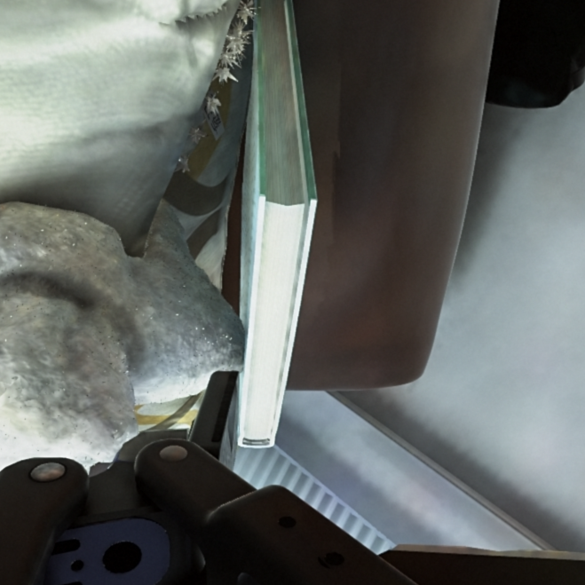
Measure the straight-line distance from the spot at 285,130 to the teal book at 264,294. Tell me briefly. About 73mm, straight-line.
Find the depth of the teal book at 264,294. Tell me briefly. 275mm or so.
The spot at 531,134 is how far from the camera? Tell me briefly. I'd estimate 871mm.
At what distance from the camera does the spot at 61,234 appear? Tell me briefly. I'd estimate 253mm.
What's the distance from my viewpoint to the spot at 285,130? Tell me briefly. About 285mm.
